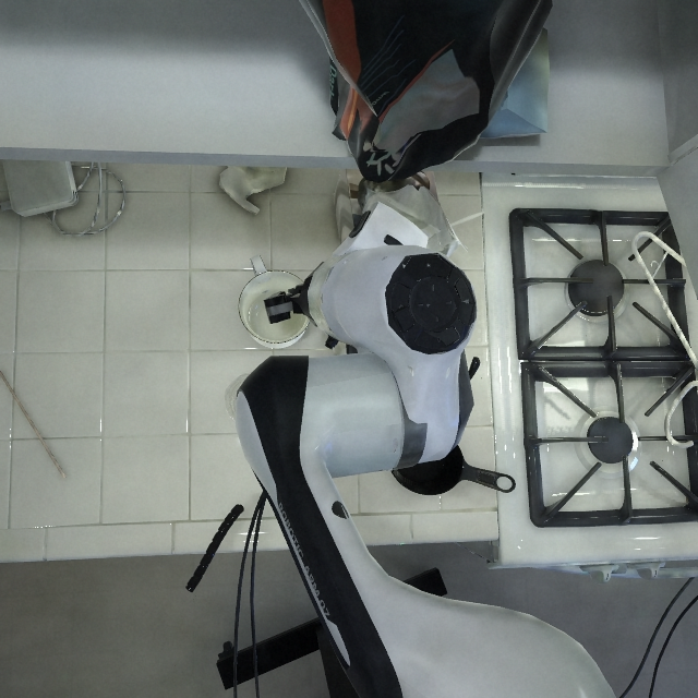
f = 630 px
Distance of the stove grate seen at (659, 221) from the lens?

37.5 inches.

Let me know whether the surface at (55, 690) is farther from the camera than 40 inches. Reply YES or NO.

YES.

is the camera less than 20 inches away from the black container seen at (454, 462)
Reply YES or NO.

NO.

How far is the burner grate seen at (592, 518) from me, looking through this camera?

34.3 inches.

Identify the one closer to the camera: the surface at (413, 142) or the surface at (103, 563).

The surface at (413, 142).

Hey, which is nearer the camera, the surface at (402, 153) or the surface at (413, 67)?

The surface at (413, 67).

